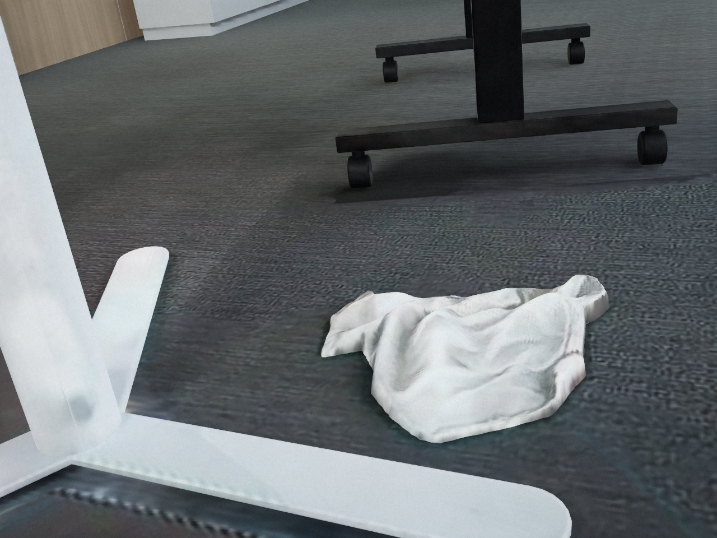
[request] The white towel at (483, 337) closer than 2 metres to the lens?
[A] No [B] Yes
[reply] [B] Yes
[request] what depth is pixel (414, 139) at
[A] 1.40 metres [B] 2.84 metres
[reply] [A] 1.40 metres
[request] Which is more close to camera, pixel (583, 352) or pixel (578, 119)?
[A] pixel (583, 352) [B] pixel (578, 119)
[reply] [A] pixel (583, 352)
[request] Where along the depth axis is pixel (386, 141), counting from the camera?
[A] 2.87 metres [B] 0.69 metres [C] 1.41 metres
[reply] [C] 1.41 metres
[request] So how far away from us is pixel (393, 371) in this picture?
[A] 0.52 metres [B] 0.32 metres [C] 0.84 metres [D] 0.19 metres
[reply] [C] 0.84 metres
